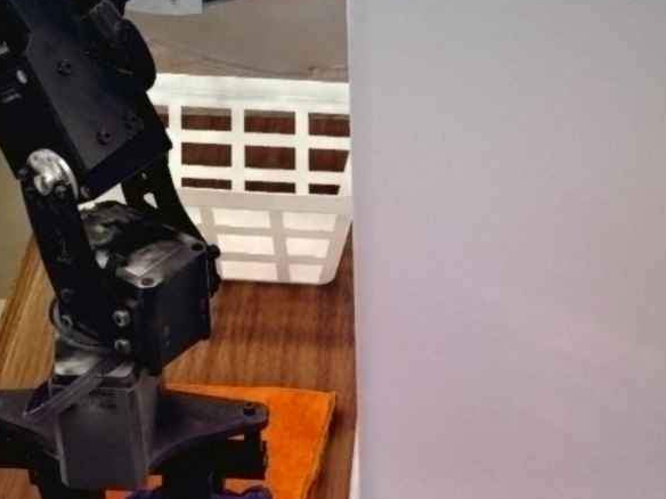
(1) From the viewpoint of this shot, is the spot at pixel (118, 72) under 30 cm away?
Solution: no
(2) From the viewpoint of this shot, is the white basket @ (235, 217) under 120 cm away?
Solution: yes
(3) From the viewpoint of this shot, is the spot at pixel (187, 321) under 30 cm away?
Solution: no
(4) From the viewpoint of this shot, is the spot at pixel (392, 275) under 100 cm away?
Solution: yes
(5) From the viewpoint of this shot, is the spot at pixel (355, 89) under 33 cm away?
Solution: no
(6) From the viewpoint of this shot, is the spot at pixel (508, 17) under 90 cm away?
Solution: yes
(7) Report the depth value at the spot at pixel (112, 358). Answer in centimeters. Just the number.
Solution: 63.4
